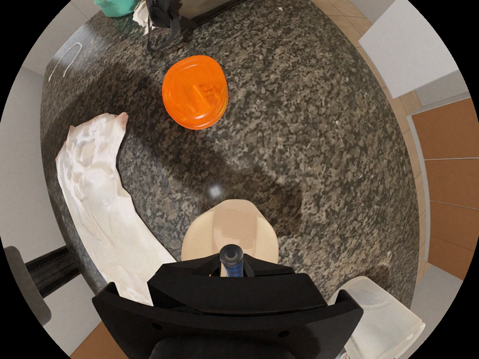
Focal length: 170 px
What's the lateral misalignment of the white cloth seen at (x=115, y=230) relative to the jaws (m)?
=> left by 0.21
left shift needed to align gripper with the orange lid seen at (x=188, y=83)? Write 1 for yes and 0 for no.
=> 1
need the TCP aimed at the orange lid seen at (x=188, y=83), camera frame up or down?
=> up
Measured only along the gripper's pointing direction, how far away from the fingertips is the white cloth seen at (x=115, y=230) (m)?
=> 0.10
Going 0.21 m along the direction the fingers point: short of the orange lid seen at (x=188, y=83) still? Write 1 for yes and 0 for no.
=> 0
